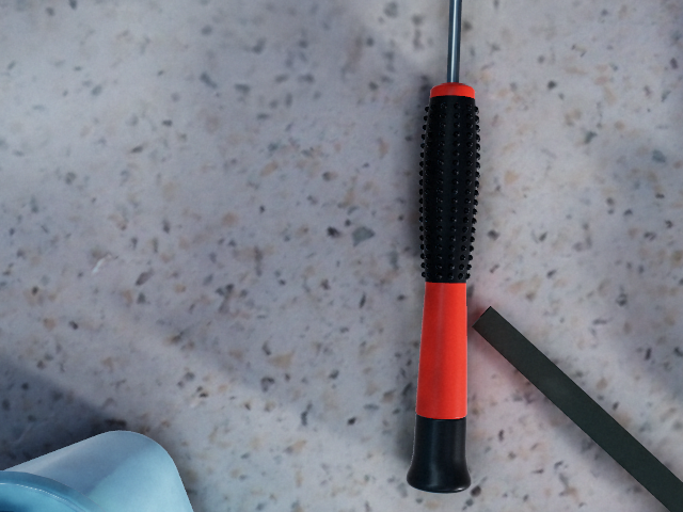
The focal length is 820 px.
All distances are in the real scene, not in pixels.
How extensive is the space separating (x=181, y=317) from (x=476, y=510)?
0.286ft

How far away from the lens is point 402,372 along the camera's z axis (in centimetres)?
20.1

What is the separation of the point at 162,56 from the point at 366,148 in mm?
55

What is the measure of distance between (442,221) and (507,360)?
1.53 inches

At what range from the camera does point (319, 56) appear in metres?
0.200

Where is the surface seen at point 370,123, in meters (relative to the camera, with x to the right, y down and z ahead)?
(0.007, -0.033, 0.200)

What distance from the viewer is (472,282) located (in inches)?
7.87

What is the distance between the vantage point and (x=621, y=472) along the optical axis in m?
0.200

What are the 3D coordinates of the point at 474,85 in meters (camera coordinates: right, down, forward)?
(0.032, -0.042, 0.199)

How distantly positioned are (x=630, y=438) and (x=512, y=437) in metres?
0.028

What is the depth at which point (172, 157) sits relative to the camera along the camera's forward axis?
0.201 m

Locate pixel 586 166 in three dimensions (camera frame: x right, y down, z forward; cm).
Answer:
(6.0, -2.2, 19.8)

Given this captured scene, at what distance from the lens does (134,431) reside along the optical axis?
20.3 cm

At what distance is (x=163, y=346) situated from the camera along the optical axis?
0.203 m

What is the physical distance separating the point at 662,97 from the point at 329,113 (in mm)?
81

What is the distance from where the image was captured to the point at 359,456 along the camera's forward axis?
0.662 feet

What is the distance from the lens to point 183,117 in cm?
20.1

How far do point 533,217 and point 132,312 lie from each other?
101mm
